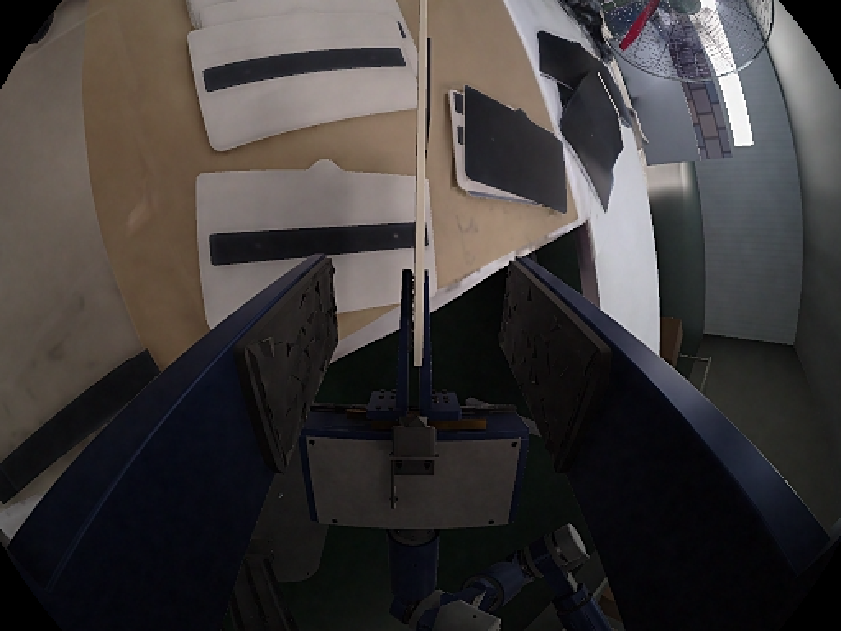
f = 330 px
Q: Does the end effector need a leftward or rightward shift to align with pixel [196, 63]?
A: left
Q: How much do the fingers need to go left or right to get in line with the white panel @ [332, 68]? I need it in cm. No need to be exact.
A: 10 cm left
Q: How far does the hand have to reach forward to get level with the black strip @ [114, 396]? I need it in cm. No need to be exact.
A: 8 cm
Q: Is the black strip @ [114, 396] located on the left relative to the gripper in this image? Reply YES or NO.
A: YES
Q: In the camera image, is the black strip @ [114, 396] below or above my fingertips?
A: below
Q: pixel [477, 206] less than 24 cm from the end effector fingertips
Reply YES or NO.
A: NO
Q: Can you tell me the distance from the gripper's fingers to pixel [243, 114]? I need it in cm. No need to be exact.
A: 32 cm
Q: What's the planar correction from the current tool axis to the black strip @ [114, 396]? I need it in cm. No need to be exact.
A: 29 cm left and 12 cm down
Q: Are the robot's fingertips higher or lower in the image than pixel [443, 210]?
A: lower
